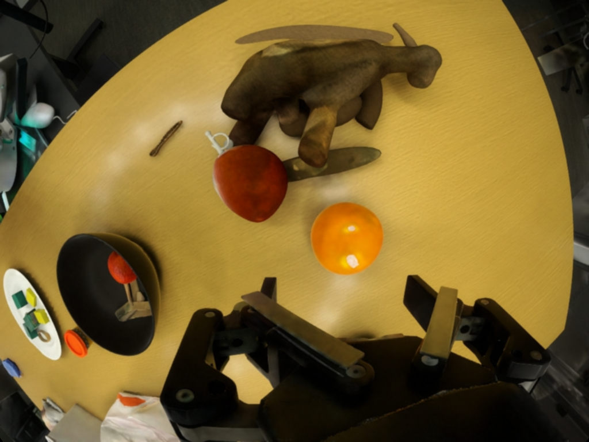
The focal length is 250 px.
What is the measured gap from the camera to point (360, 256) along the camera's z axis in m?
0.23

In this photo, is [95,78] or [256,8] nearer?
[256,8]

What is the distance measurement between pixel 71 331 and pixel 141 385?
17.0 cm

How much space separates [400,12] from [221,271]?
0.42 meters

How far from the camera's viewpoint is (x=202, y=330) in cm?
8.9

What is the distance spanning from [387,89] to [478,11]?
260mm

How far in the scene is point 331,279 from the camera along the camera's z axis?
30.2cm

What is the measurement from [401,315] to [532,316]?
1.190 feet

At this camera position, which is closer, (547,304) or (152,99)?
(152,99)

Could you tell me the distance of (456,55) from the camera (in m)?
0.25

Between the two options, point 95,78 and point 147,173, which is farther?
point 95,78

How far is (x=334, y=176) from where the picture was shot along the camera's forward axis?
27.8 centimetres

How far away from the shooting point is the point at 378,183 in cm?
28.1

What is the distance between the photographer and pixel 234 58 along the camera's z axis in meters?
0.25

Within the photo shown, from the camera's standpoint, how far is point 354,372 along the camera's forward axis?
6.4 centimetres

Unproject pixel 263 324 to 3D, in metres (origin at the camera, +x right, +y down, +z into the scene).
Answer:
(-0.012, 0.042, 0.095)

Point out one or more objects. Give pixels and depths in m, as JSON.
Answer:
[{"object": "orange fruit", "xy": [346, 249], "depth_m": 0.234}, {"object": "rounded red toy", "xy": [249, 193], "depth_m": 0.207}, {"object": "black bowl", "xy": [77, 286], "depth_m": 0.265}]

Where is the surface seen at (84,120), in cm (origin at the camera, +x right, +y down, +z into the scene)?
(-30.3, -14.5, 25.4)
